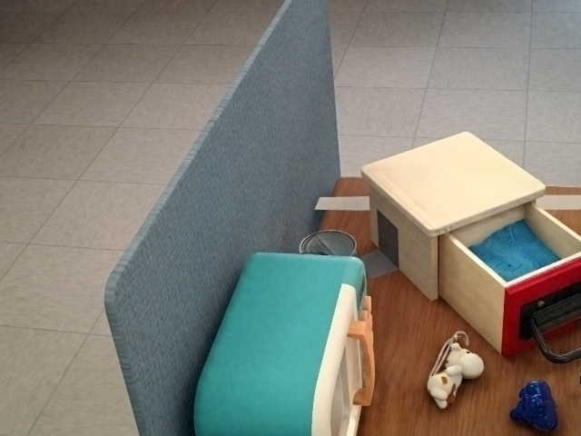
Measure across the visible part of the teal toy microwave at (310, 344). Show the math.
Real size ≈ 14.0 cm
Endpoints: (213, 344), (373, 344)
Size in the image = 373 - 213 = 160 px
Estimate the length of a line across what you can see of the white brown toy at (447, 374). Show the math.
Real size ≈ 5.9 cm
Endpoints: (429, 394), (469, 351)
Size in the image = √((469 - 429)² + (394 - 351)²) = 59 px
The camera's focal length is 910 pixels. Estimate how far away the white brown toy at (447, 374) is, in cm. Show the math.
Distance from the camera = focal length × real size / size in the image = 910 × 5.9 / 59 = 91.0 cm
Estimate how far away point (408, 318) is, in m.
0.969
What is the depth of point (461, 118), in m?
2.657
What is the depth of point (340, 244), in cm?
100.0
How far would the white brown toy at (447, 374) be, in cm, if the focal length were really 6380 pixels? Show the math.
Distance from the camera = focal length × real size / size in the image = 6380 × 5.9 / 59 = 638.0 cm
